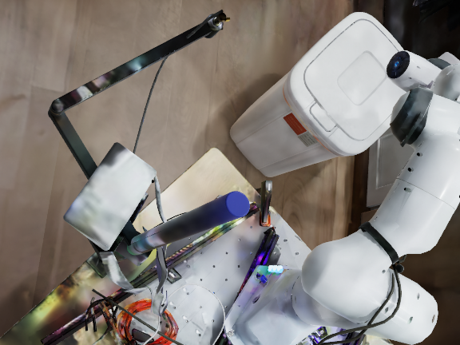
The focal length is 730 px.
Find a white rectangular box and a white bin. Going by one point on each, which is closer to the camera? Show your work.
White rectangular box: pixel (110, 210), depth: about 117.4 cm
White bin: pixel (284, 149), depth: about 227.7 cm
Compare the depths: 117.4 < 227.7
Answer: white rectangular box
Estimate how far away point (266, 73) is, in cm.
263.3
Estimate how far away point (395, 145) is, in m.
2.446
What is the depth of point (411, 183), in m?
1.198
